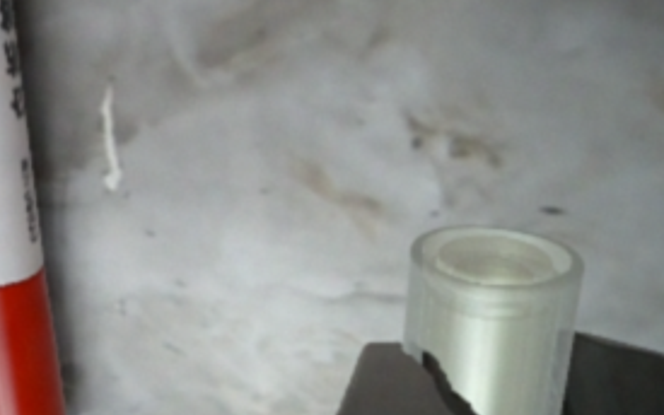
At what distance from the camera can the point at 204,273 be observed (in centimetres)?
13.7

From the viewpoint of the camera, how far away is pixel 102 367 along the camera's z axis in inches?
5.78

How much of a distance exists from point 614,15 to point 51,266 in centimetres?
10.3

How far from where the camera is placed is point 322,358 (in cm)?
13.9

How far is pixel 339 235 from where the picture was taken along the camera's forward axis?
130mm

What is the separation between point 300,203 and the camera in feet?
0.425

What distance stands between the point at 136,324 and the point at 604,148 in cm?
8.7

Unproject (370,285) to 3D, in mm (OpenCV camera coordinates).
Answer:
(6, 14, 133)

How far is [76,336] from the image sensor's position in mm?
145

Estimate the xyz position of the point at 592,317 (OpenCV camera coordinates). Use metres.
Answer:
(0.043, 0.018, 0.129)

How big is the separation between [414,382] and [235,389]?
9.5 cm

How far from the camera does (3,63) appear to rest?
0.386 ft

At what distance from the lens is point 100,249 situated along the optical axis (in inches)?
5.44
